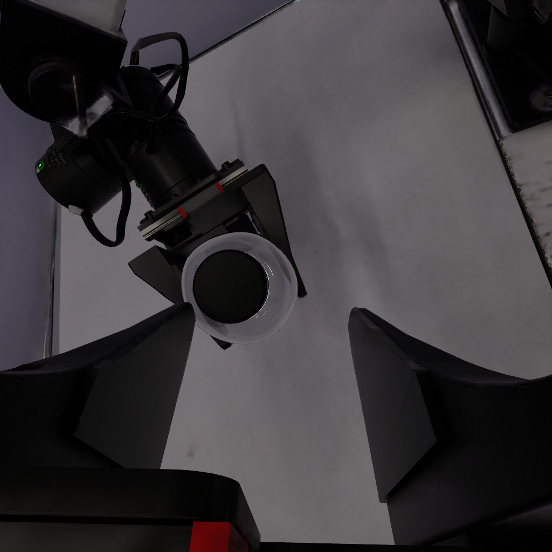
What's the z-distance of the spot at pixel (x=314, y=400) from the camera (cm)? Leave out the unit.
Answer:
42.9
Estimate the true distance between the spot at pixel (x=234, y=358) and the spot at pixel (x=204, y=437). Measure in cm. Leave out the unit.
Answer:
10.9
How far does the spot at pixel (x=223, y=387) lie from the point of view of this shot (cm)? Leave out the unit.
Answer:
48.2
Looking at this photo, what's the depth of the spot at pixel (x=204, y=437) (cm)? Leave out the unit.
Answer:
47.8
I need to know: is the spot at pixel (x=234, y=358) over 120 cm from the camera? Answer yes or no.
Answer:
no
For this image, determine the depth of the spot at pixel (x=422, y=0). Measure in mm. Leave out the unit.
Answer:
477
